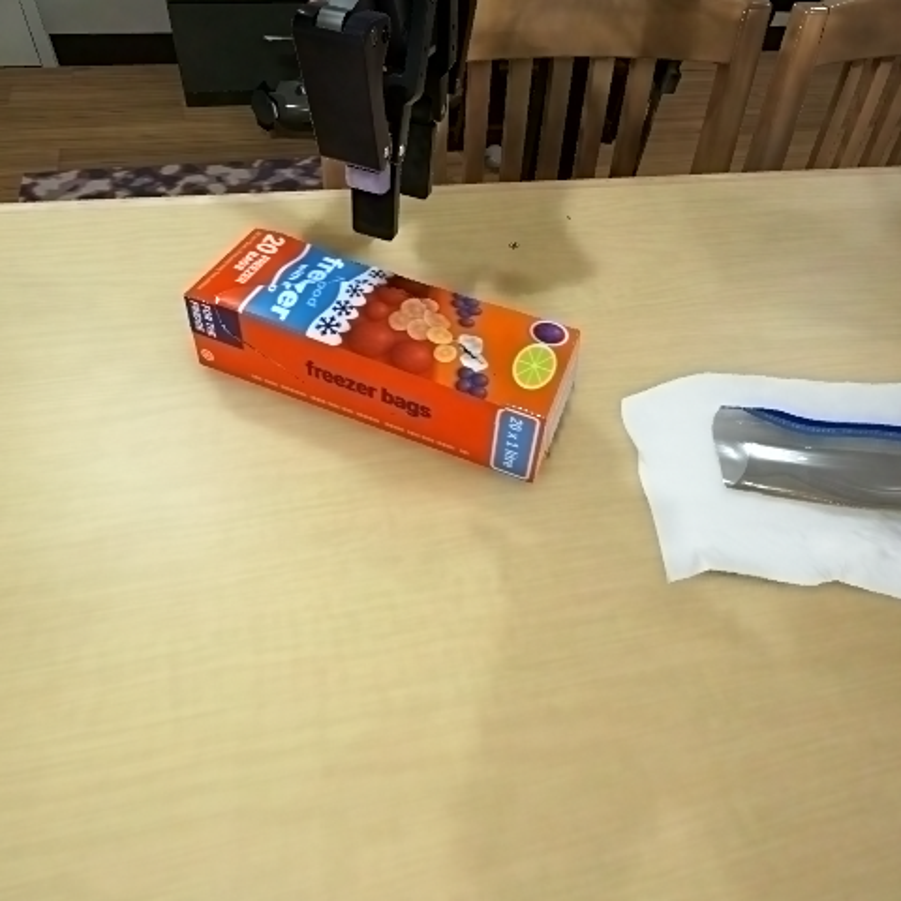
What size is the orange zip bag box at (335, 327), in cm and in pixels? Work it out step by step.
True span ≈ 21.8 cm
Edges: (201, 279), (563, 409)
Apparent span = √((563 − 201)² + (409 − 279)²) = 385 px
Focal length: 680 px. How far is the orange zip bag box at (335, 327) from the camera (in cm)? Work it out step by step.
Depth = focal length × true span ÷ apparent span = 680 × 21.8 ÷ 385 = 38.5 cm
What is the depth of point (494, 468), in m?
0.39
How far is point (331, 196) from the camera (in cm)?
56.2
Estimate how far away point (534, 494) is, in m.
0.38
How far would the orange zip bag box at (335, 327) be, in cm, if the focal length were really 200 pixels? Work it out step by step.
Depth = focal length × true span ÷ apparent span = 200 × 21.8 ÷ 385 = 11.3 cm
